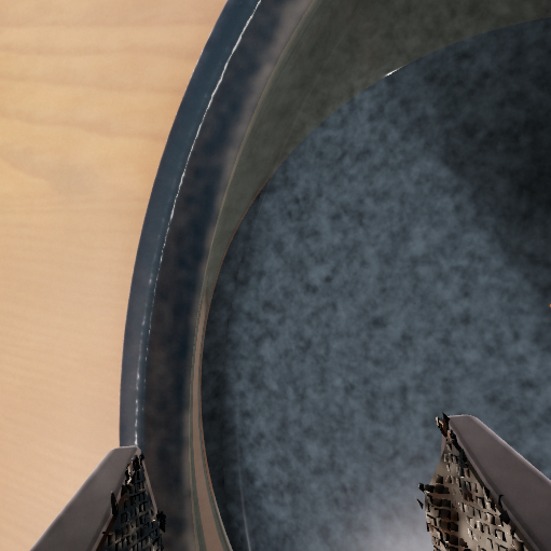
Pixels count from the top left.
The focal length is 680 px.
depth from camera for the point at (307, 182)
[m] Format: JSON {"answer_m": 0.18}
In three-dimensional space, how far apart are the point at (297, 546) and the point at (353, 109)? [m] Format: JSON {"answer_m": 0.12}
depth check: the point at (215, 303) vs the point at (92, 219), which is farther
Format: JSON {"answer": "point at (92, 219)"}
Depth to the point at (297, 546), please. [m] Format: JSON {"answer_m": 0.18}
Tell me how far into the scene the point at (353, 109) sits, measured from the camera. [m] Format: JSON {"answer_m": 0.17}
